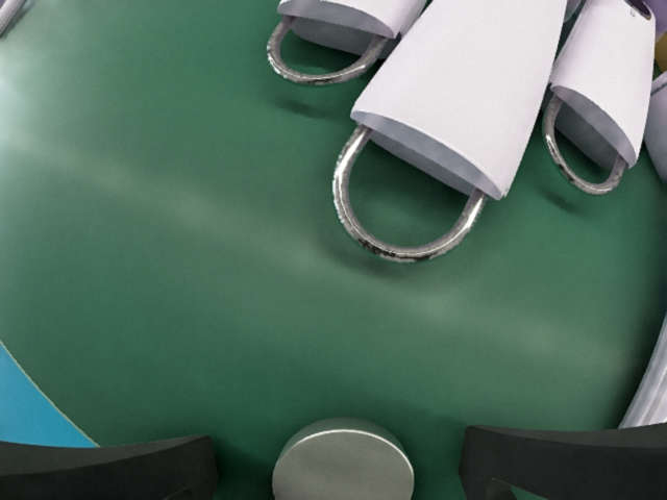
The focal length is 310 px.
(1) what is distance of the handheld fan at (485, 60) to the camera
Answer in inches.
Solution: It's about 2.0 inches away.
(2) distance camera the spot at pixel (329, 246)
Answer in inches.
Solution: I'd say 2.8 inches.
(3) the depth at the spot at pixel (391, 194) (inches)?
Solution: I'd say 2.9 inches.
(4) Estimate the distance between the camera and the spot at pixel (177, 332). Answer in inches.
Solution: That's 2.6 inches.
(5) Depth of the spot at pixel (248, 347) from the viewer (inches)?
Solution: The depth is 2.6 inches.
